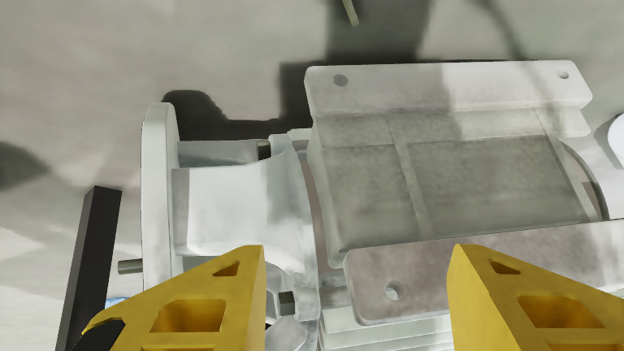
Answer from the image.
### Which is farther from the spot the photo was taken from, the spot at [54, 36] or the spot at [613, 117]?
spot at [613, 117]

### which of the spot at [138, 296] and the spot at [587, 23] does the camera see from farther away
spot at [587, 23]

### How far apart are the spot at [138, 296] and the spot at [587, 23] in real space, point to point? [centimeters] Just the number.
30.5

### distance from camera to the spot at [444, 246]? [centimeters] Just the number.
23.2

